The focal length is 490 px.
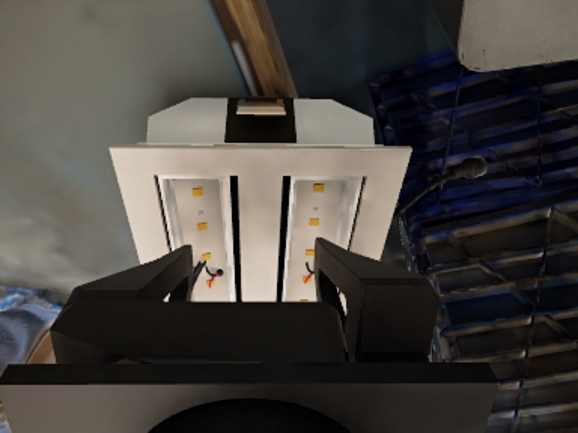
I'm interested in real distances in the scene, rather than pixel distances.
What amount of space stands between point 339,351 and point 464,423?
30mm

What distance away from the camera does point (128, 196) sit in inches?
7.11

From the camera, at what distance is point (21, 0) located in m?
0.165

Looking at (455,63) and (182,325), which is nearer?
(182,325)

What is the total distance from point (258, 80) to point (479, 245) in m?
0.632

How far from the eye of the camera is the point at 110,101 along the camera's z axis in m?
0.195

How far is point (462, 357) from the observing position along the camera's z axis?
2.044 ft

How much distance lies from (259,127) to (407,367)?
0.107 meters

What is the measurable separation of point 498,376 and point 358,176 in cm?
53.2

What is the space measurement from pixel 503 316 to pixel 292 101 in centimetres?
55.0

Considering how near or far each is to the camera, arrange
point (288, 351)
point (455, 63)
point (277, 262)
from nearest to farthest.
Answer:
point (288, 351) < point (277, 262) < point (455, 63)

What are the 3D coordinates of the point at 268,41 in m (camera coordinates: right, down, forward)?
(-0.008, -0.065, 0.181)

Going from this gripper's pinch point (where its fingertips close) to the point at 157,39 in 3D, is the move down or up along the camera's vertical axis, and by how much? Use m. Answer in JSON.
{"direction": "up", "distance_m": 0.081}

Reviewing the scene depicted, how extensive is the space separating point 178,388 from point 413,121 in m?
0.919

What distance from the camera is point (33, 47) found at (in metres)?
0.177

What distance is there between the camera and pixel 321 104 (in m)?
0.195

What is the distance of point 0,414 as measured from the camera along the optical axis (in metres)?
0.277

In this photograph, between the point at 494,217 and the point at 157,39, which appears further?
the point at 494,217

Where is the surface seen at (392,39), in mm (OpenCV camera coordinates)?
(213, -367, 1036)

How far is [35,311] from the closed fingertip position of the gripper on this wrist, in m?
0.172

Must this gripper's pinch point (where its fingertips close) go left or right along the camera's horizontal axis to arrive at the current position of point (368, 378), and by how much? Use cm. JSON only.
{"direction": "right", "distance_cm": 3.1}

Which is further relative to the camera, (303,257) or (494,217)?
(494,217)

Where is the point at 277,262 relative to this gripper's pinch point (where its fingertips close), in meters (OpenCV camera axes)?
(0.010, 0.004, 0.009)

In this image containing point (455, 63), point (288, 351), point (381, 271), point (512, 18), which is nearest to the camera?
point (288, 351)

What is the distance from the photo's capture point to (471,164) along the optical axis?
281 millimetres

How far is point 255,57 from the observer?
184mm

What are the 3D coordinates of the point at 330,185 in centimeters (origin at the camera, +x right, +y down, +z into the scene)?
(1.6, -1.2, 19.4)
